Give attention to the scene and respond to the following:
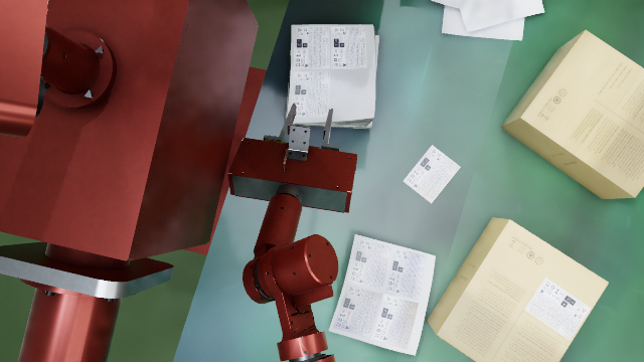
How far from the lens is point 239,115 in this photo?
1361mm

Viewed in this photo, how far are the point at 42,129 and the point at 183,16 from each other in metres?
0.158

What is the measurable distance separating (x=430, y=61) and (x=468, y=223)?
0.964 ft

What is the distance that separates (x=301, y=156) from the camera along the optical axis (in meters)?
0.631

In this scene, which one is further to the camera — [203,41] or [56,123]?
[203,41]

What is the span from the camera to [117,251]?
395 millimetres

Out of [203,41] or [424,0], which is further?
[424,0]

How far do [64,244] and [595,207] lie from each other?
31.20 inches

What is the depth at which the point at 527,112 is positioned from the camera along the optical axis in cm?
72.6

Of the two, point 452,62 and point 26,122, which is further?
point 452,62

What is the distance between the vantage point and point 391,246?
0.805 m

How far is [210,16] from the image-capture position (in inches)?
18.15

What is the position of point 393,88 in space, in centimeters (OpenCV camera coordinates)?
(12.8, -16.4, 83.0)

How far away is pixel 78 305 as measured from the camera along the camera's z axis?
449 mm

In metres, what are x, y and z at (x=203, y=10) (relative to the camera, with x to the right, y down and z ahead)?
(-0.112, -0.162, 0.441)

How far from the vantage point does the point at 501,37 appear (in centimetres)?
82.3
